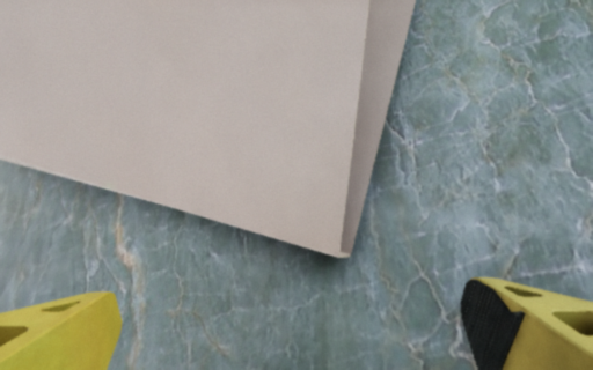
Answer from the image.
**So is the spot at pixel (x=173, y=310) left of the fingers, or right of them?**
left

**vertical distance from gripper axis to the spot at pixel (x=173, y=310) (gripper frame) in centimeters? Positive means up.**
-7.3

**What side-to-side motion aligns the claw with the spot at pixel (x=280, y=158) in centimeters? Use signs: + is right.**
-0.3

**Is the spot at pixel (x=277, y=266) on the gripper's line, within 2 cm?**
no

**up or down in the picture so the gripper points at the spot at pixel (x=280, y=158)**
up

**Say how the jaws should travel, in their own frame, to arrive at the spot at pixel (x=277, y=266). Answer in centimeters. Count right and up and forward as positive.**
(-0.6, -4.2, 6.2)

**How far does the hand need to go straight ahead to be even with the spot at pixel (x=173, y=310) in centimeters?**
6.5

